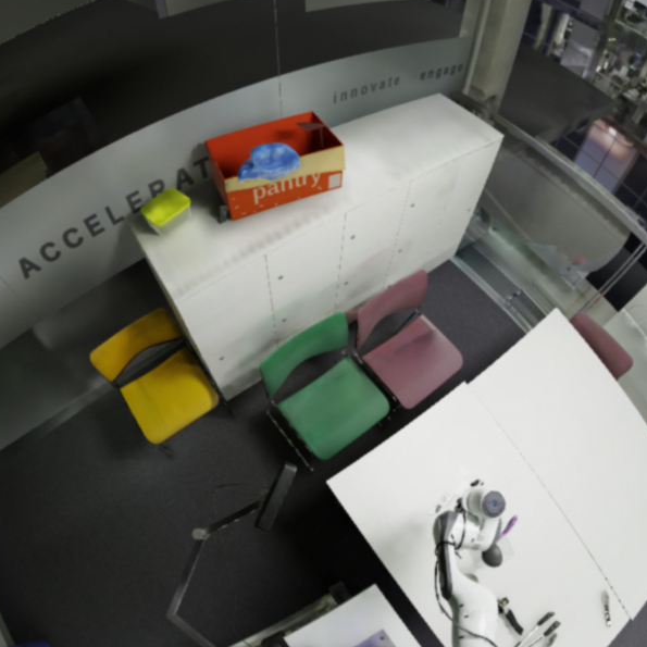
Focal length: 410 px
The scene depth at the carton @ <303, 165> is 1.48 meters.
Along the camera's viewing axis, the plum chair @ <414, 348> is 2.13 meters out.
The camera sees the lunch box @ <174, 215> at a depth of 1.48 meters.
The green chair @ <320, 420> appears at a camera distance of 1.92 meters.
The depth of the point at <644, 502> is 1.44 meters.
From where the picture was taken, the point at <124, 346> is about 1.74 meters away.
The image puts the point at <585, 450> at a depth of 1.58 meters.
